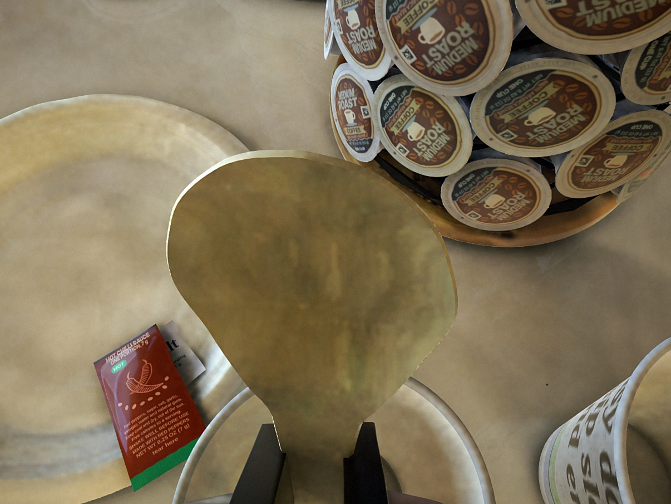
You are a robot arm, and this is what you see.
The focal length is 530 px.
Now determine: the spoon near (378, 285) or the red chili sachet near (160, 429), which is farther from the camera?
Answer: The red chili sachet, I'd say.
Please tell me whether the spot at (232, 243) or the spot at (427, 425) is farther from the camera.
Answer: The spot at (427, 425).
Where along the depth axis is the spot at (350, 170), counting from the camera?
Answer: Looks like 51 millimetres.
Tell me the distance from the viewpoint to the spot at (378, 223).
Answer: 60 millimetres from the camera.
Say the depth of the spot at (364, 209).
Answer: Roughly 59 millimetres.
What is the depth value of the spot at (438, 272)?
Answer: The depth is 61 millimetres.
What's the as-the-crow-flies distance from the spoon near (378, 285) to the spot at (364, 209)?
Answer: Around 16 millimetres.
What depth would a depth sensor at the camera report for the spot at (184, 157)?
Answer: It's 318 millimetres away.
